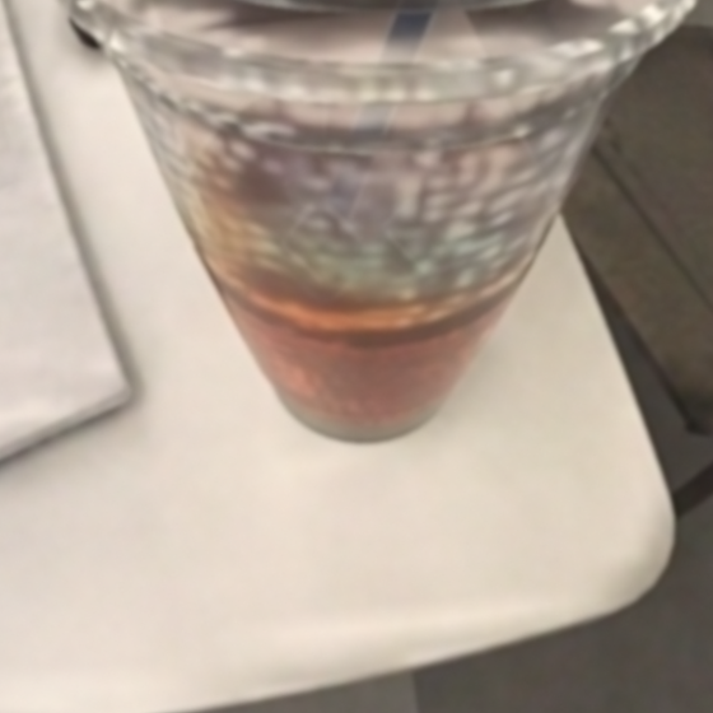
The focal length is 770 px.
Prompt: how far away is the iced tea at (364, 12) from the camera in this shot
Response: The iced tea at (364, 12) sits about 0.080 m away.

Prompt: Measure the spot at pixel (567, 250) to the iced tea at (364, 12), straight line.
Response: Roughly 0.189 m.

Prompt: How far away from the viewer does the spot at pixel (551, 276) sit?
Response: Roughly 0.250 m.

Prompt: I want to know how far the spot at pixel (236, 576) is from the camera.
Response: Depth: 0.203 m.

